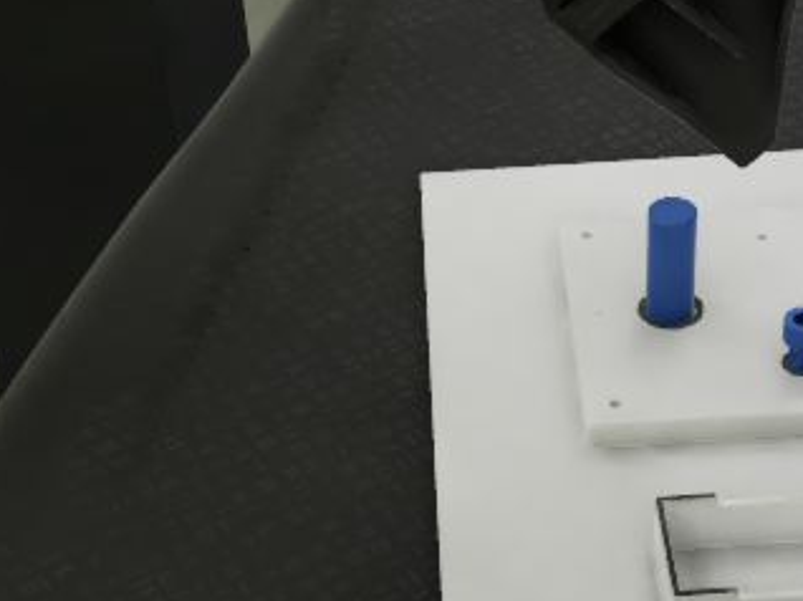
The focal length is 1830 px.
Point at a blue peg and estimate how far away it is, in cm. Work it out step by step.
Location: (675, 294)
Edge pixels: (671, 197), (671, 325)
Apparent size = 325 - 197 = 128 px
Actual size ≈ 4.4 cm
Depth = focal length · actual size / apparent size = 1830 · 4.4 / 128 = 62.9 cm
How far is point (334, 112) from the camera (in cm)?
74.1
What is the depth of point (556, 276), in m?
0.640
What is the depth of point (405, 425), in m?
0.588
